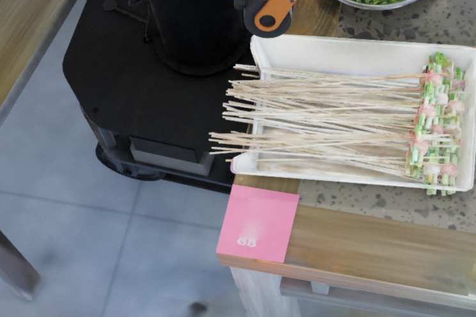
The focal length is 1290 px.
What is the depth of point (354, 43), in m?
1.95
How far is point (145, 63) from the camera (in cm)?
245.7
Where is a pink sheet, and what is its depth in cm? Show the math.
Location: (255, 226)
Edge pixels: (225, 216), (290, 231)
Apparent size = sqrt((290 - 225)^2 + (231 - 216)^2) = 67 px
Real size ≈ 10.1 cm
Distance from the camera = focal length * real size / apparent size = 1290 * 10.1 / 67 = 194.5 cm
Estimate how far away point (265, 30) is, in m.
1.59
